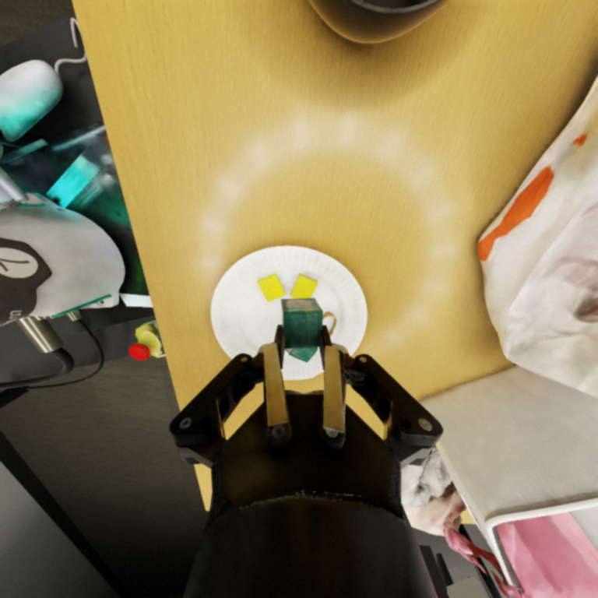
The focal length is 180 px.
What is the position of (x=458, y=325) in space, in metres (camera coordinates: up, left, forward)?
(-0.041, -0.252, 0.289)

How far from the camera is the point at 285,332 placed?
0.541ft

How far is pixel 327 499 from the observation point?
0.170 feet

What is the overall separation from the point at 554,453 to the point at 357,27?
1.576 ft

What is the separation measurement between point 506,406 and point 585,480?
0.09m

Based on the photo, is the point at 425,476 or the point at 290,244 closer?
the point at 290,244

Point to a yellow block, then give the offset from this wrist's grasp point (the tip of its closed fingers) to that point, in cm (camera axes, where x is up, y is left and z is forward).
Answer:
[270, 293], offset (4.1, 4.2, 7.1)

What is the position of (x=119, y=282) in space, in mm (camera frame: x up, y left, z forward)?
(29, 311, 316)

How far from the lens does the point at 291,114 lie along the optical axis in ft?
0.63

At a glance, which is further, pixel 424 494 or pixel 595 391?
pixel 424 494

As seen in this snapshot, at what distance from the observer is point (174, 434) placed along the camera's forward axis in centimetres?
8.7

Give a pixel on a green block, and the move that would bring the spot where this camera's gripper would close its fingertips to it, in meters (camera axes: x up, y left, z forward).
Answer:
(304, 312), offset (0.022, -0.002, -0.025)

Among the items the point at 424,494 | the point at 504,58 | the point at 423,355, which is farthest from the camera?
the point at 424,494

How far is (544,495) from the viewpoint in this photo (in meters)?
0.20

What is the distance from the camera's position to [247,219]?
23.1 cm

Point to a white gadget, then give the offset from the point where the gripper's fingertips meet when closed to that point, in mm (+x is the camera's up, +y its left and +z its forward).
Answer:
[36, 93], offset (275, 311, 32)

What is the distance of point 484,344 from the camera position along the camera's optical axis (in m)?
0.30

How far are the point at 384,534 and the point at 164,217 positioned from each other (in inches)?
12.30

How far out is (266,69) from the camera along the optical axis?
0.18m

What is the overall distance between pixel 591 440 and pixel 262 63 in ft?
1.81
